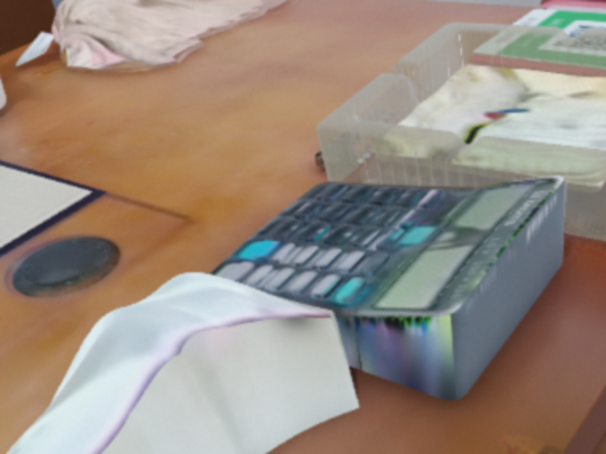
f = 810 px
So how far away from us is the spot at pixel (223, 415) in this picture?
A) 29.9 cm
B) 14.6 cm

A

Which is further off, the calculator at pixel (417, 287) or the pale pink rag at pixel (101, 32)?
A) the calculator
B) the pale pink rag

B

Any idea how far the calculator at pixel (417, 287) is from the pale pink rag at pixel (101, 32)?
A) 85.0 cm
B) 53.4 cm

B

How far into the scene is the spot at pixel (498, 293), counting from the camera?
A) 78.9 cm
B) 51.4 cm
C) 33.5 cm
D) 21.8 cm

C

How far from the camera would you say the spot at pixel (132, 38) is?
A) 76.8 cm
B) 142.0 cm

A

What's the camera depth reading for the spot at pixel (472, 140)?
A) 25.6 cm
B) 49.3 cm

B

